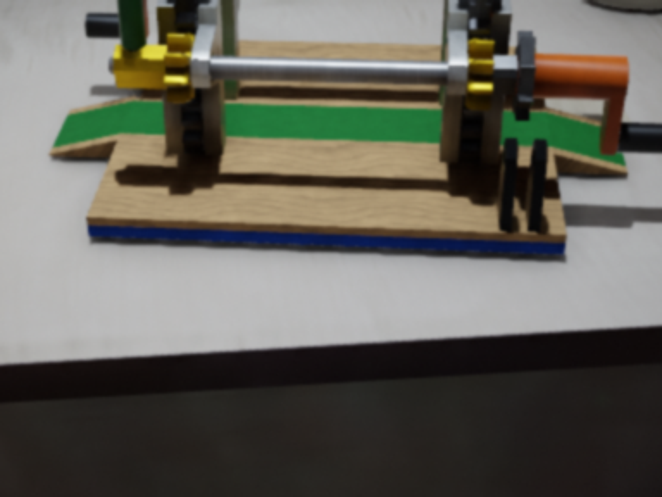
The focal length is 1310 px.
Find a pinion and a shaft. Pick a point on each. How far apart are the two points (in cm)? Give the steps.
Pinion: at (176, 76), depth ≈ 54.5 cm
Shaft: at (281, 64), depth ≈ 54.8 cm
Offset in the image plane ≈ 4.4 cm
Depth offset = 54.8 − 54.5 = 0.3 cm
Total distance = √(offset in the image plane² + depth offset²) = √(4.4² + 0.3²) = 4.4 cm
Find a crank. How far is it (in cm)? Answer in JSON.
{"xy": [550, 71], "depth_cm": 53.3}
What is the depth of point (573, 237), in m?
0.56
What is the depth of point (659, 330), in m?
0.51
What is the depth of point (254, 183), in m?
0.58
